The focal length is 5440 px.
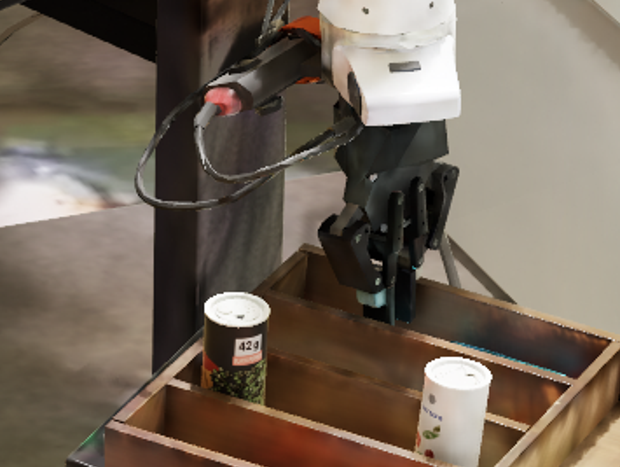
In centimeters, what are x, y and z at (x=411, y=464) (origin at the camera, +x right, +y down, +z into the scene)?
(6.4, 14.6, 343.5)

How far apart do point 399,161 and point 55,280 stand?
1689 mm

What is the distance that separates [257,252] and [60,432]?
30.23 inches

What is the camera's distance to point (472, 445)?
345.1cm

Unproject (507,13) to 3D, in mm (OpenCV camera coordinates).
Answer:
(183, -204, 5058)

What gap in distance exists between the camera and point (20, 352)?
507.0 cm

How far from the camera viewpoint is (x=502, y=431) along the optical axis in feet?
11.421

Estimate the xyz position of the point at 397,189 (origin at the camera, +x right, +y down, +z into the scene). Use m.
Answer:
(0.057, -0.029, 3.577)

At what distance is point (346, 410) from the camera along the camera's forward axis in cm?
353.1

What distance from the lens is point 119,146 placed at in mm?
5469

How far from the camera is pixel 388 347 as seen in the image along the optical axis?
358.3 centimetres

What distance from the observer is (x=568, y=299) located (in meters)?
5.038

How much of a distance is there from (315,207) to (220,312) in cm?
187.1

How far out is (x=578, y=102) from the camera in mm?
4946

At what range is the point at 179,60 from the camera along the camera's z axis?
410.2 centimetres
